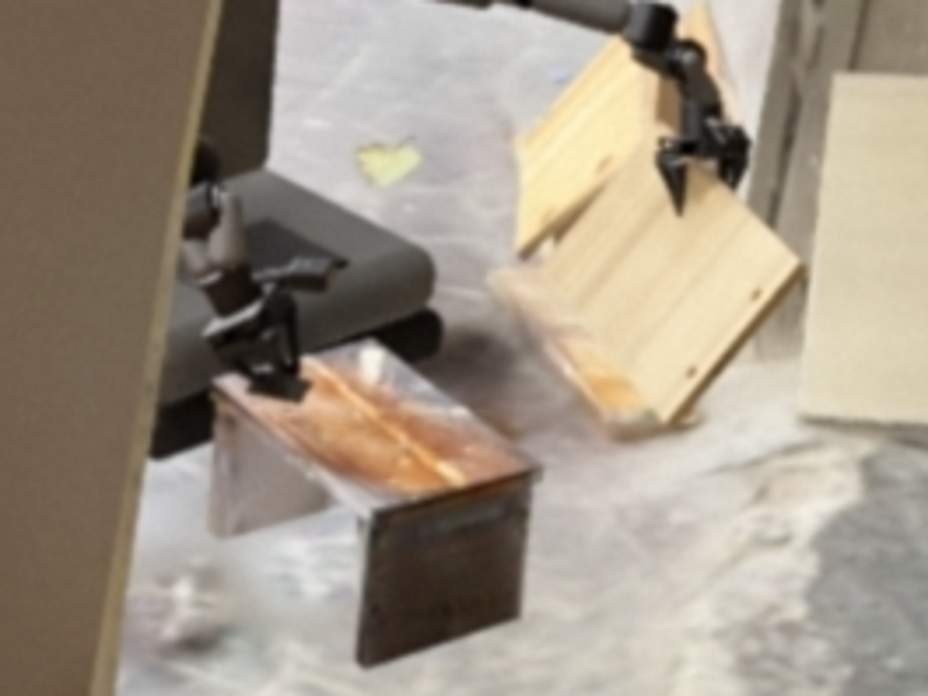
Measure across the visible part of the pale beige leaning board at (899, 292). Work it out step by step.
True size ≈ 42.3 cm
Endpoints: (885, 426), (922, 77)
Apparent size = √((922 − 885)² + (426 − 77)²) = 351 px
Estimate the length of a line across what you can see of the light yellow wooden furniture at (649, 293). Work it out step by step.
True size ≈ 26.1 cm
Endpoints: (599, 343), (742, 201)
Apparent size = √((742 − 599)² + (343 − 201)²) = 202 px
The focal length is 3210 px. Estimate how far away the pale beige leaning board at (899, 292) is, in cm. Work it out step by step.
Distance = focal length × true size ÷ apparent size = 3210 × 42.3 ÷ 351 = 386.8 cm
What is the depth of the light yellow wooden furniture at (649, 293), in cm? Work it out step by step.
Distance = focal length × true size ÷ apparent size = 3210 × 26.1 ÷ 202 = 414.8 cm
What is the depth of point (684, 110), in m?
4.09
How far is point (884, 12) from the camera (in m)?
3.89
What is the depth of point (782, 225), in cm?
407.0
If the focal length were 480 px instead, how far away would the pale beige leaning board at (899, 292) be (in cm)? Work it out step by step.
Distance = focal length × true size ÷ apparent size = 480 × 42.3 ÷ 351 = 57.8 cm
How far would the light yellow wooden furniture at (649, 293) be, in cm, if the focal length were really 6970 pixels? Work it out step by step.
Distance = focal length × true size ÷ apparent size = 6970 × 26.1 ÷ 202 = 900.6 cm
